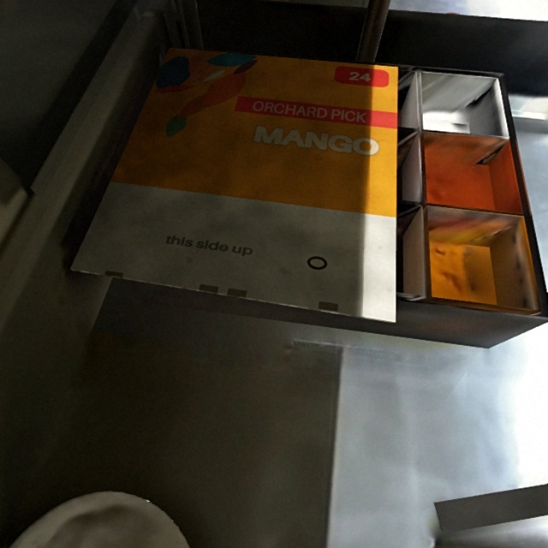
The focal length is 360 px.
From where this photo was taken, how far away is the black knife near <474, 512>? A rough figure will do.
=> 33 centimetres.
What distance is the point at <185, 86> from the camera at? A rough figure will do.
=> 43 centimetres.
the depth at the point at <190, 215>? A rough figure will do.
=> 35 centimetres.
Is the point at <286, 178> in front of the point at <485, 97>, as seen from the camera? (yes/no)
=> Yes.
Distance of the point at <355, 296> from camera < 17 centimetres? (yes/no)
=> No.
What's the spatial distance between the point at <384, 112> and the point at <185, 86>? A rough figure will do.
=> 24 centimetres.
